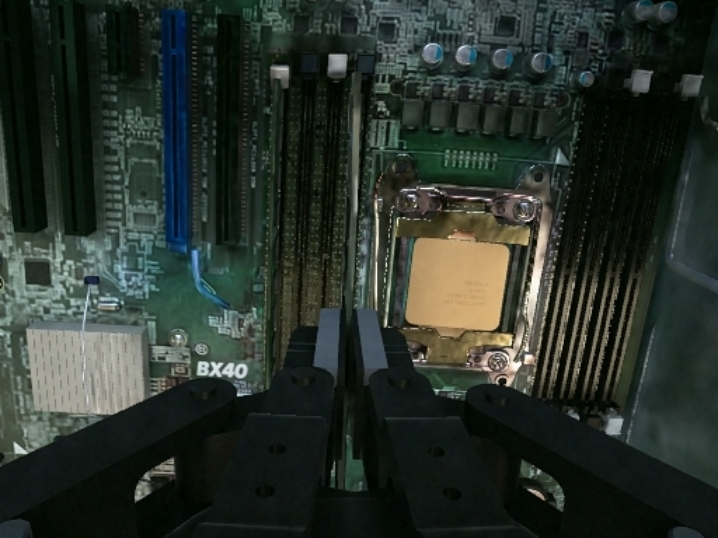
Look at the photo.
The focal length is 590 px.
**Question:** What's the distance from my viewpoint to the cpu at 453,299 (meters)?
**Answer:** 0.258

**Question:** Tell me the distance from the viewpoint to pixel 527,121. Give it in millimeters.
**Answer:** 237

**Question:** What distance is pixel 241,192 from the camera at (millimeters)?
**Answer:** 247

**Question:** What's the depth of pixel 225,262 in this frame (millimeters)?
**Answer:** 257

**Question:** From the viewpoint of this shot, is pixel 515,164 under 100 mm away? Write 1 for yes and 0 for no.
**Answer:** 0

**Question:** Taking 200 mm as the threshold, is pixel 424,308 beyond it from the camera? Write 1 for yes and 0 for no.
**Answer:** 1

